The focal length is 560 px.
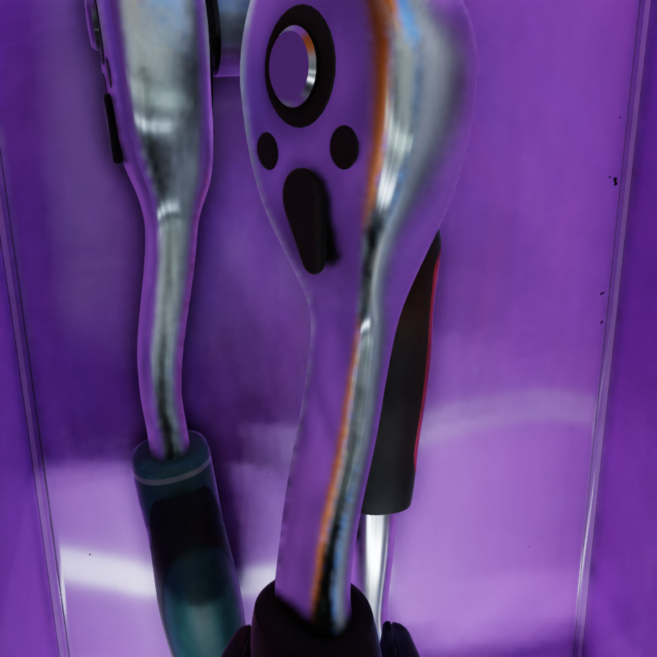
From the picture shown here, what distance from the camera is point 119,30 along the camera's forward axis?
80 mm

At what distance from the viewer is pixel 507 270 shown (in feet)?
0.439

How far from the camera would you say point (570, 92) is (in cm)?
12.8

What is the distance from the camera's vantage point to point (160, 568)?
108 millimetres

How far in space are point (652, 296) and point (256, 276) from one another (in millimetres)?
93

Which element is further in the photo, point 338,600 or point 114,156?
point 114,156

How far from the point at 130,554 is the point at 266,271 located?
0.072 m

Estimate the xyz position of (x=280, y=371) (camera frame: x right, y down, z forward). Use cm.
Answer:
(-1.1, 1.0, 12.7)

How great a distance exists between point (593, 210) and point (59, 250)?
12.1 centimetres

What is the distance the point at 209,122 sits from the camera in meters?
0.090

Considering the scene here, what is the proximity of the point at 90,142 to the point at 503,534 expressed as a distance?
13.8cm

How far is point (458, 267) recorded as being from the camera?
0.431 feet

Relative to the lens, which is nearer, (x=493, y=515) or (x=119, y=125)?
(x=119, y=125)

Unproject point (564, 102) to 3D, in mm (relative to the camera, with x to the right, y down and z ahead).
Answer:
(54, -52, 128)

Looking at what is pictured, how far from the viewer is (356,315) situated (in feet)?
0.218

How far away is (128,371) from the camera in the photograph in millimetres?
120

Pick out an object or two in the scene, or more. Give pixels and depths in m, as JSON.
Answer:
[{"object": "silver ratchet wrench", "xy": [177, 167], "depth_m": 0.091}]
